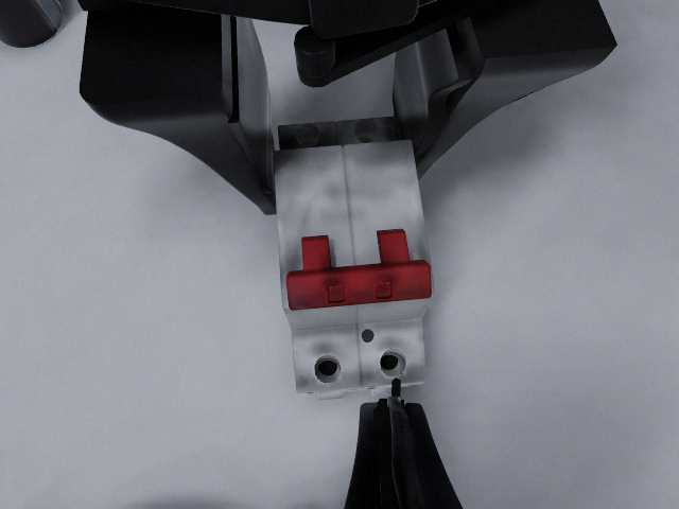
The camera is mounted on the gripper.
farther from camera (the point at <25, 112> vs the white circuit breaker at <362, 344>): the point at <25, 112>
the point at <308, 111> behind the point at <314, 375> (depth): 7.1 cm
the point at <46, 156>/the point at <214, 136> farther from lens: the point at <46, 156>
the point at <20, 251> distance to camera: 18.4 cm
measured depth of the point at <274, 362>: 17.1 cm
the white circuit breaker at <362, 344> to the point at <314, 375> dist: 1.5 cm
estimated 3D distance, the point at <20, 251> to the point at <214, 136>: 12.8 cm
